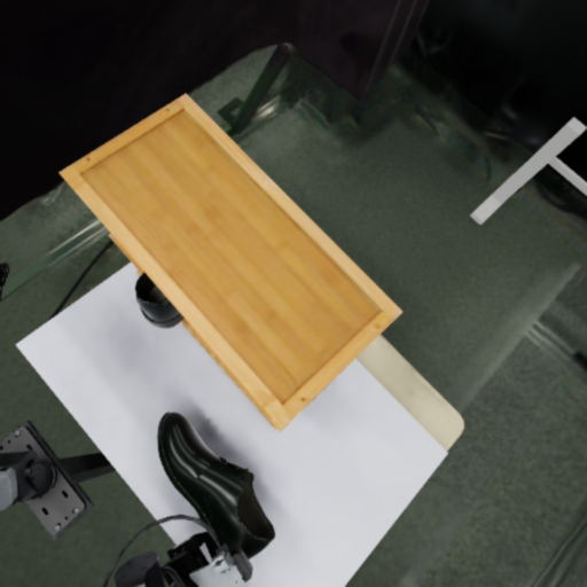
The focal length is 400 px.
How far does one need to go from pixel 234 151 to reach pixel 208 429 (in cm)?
54.8

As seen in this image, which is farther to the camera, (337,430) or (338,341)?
(337,430)

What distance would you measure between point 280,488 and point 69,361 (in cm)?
50.7

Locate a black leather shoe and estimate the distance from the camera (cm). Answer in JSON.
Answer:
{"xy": [239, 507], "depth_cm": 74.4}

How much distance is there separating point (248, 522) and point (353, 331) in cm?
44.3

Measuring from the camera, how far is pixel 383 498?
2.718ft

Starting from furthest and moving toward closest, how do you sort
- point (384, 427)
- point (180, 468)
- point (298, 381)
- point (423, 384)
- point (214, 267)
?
point (423, 384)
point (384, 427)
point (180, 468)
point (214, 267)
point (298, 381)

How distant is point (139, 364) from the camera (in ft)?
2.814

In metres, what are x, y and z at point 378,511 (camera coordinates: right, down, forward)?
(0.173, 0.442, 0.819)

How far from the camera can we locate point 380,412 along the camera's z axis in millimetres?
884

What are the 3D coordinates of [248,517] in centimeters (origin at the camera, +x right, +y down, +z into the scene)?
(-8.2, 40.7, 73.5)

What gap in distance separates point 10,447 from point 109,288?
35.4 centimetres

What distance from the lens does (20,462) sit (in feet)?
2.072

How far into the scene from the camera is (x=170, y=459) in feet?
2.293

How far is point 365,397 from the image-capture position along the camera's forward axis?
35.05 inches

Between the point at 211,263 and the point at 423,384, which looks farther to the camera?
the point at 423,384

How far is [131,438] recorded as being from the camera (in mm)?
810

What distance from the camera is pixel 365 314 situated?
54.6 cm
